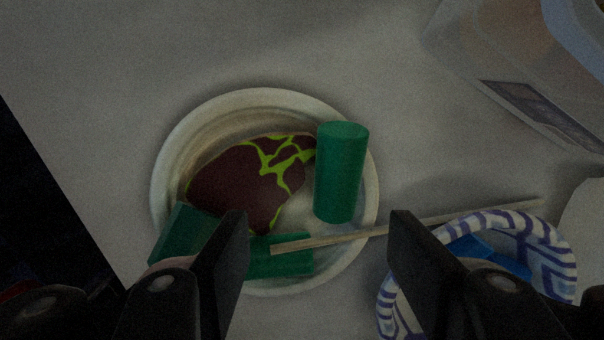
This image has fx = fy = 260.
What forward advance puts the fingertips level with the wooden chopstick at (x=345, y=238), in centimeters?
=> 6.7 centimeters
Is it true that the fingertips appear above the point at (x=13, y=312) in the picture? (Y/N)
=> Y
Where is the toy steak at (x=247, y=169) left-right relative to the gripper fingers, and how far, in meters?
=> 0.041 meters left
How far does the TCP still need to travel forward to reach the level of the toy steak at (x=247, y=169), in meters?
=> 0.070 meters
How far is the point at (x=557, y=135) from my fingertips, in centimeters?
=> 18.0 centimeters
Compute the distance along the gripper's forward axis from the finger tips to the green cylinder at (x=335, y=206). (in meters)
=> 0.056 meters
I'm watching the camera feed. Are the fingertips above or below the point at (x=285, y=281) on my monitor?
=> above
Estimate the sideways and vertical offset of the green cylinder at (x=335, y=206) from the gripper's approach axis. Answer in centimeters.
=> 1.5 centimeters right; 1.3 centimeters down
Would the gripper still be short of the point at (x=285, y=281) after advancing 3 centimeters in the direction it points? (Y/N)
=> Y
